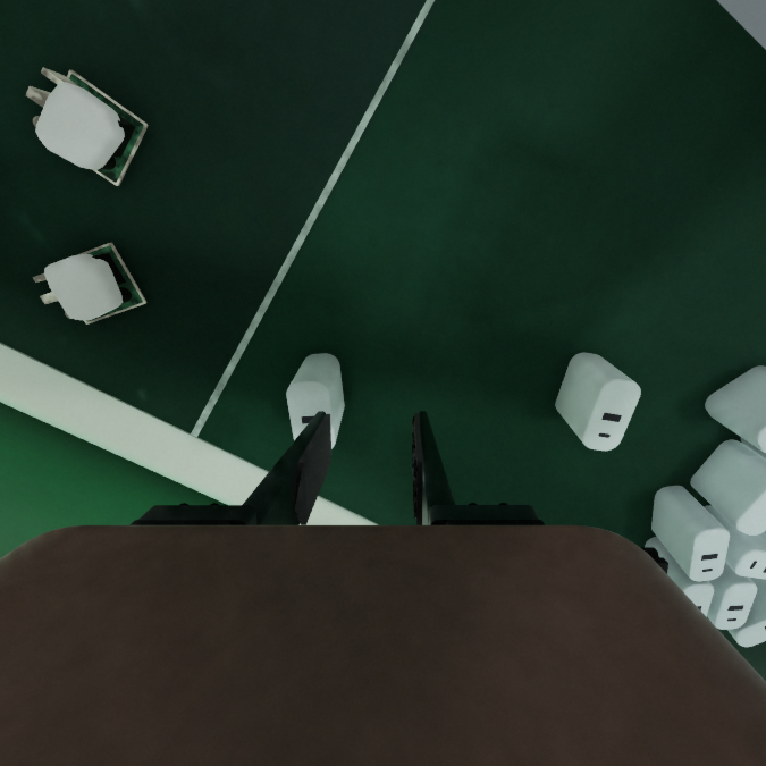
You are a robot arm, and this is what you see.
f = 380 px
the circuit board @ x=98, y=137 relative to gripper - 13.2cm to the left, 14.3cm up and 2.1cm forward
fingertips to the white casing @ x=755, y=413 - 23.7cm
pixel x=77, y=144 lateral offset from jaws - 14.3cm to the left
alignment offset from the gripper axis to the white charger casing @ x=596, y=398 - 12.5cm to the right and 0.8cm up
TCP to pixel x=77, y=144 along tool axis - 2.1cm
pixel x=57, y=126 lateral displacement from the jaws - 15.0cm to the left
